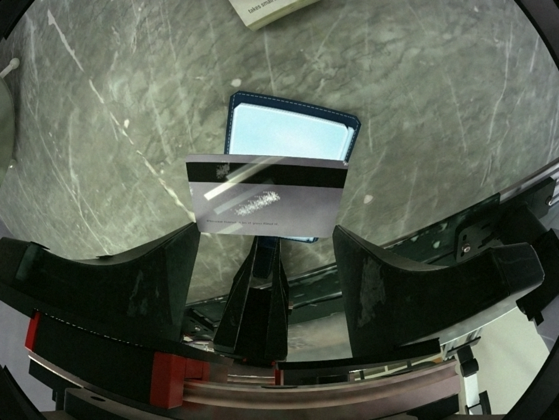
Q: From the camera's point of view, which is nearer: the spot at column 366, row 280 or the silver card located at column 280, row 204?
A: The spot at column 366, row 280
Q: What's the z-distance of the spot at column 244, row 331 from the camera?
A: 22.5 cm
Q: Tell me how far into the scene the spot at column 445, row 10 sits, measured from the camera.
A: 11.2 cm
